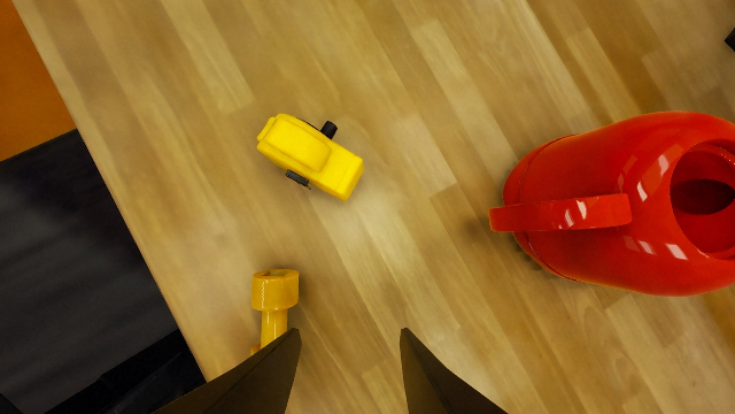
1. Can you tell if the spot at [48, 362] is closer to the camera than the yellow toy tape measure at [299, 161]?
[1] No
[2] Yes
[1] No
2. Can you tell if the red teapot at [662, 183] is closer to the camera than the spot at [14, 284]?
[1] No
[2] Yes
[2] Yes
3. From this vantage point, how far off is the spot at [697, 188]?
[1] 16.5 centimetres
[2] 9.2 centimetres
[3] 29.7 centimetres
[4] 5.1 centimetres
[1] 16.5 centimetres
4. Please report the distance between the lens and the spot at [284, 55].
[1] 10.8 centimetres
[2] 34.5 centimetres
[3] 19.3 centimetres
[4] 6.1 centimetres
[3] 19.3 centimetres
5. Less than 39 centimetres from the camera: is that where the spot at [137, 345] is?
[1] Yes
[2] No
[2] No
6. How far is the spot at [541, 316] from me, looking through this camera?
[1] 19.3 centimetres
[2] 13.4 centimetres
[1] 19.3 centimetres
